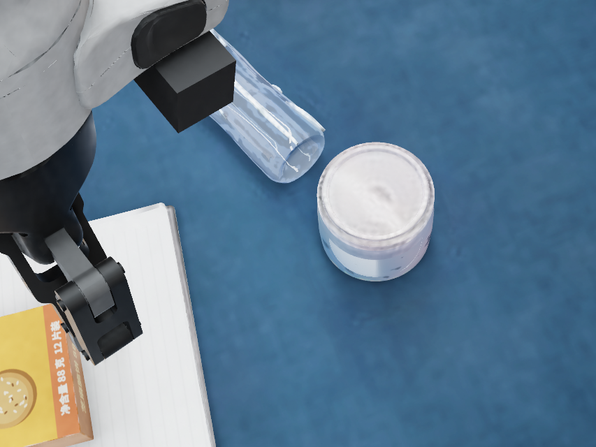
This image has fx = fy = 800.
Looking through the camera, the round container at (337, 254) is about 505 mm away.
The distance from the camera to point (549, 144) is 560 mm.
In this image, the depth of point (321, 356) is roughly 512 mm.
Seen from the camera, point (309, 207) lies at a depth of 556 mm.
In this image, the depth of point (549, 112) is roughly 570 mm.
